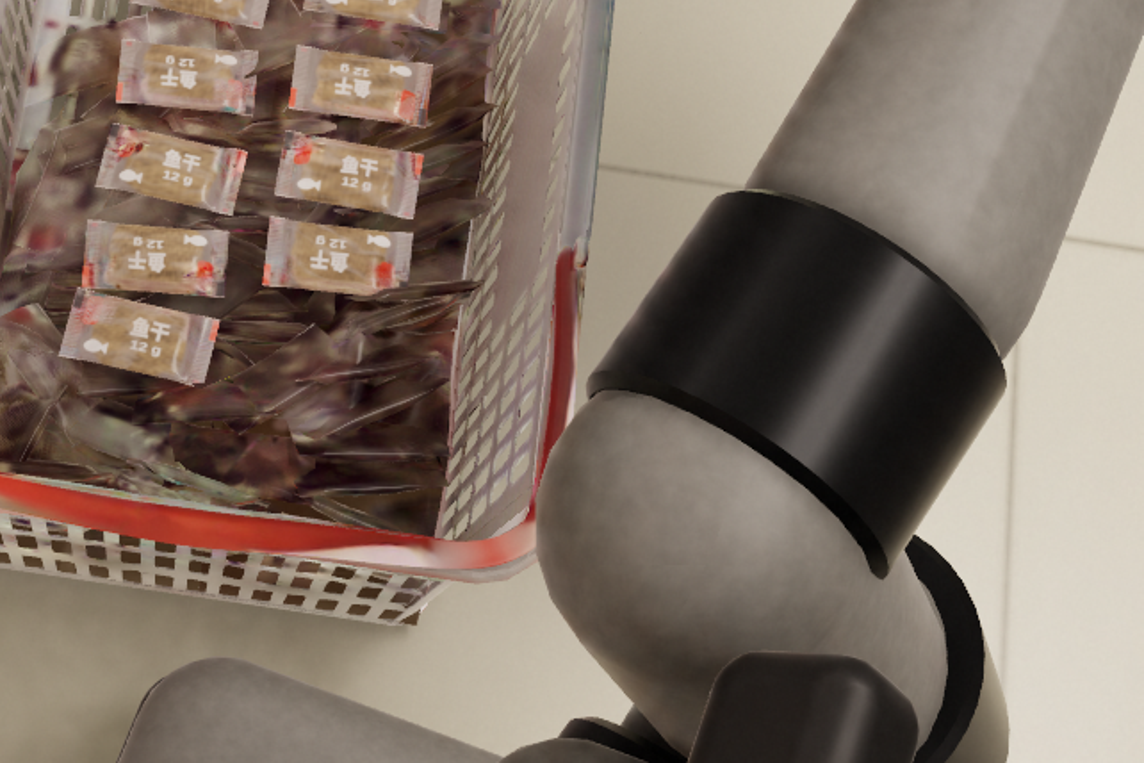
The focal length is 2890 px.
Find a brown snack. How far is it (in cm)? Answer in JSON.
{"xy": [337, 259], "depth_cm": 145.4}
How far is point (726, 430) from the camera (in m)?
0.675
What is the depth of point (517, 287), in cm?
141.0
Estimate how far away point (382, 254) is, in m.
1.458
